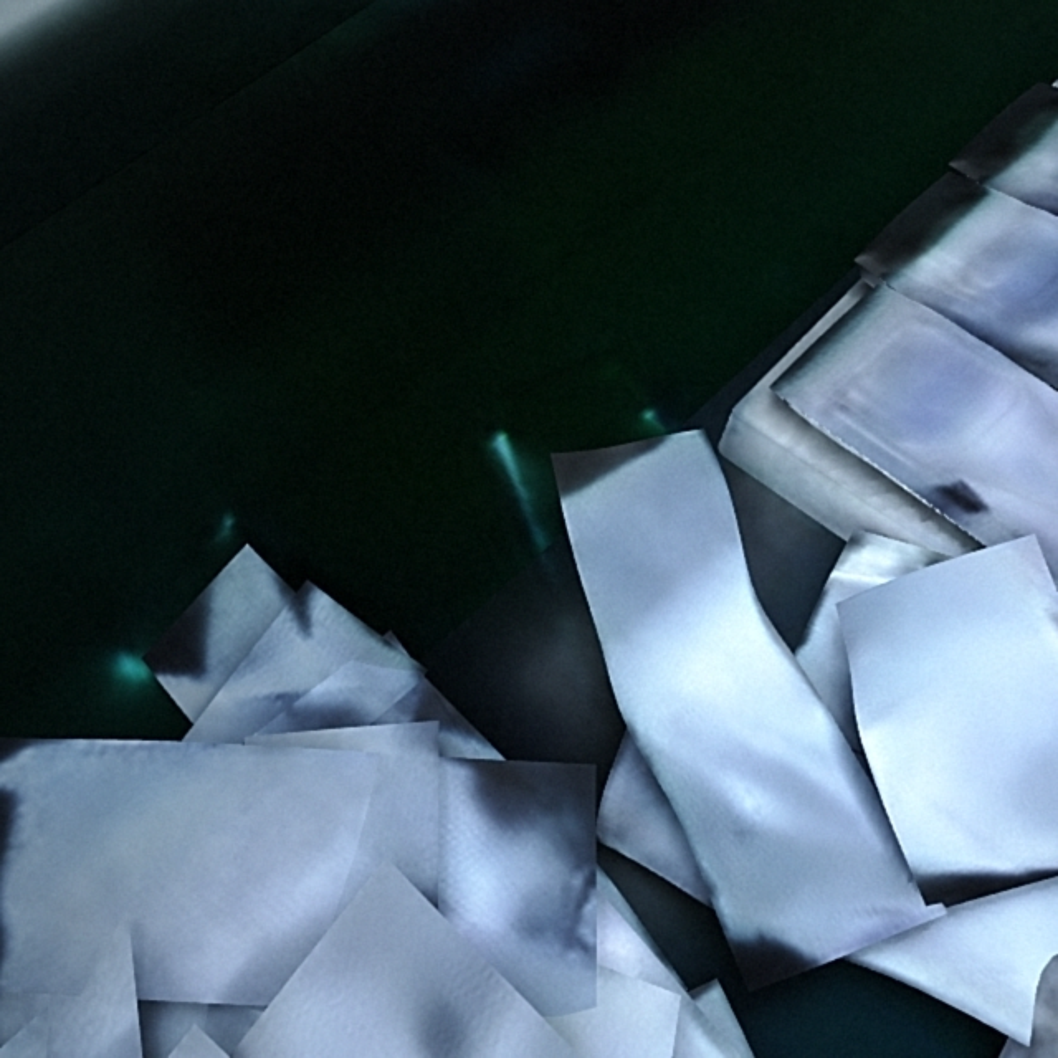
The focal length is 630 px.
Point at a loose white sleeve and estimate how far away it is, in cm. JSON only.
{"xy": [681, 607], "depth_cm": 21.5}
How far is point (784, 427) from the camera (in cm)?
22.7
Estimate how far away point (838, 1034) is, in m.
0.179
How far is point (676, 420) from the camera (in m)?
0.269
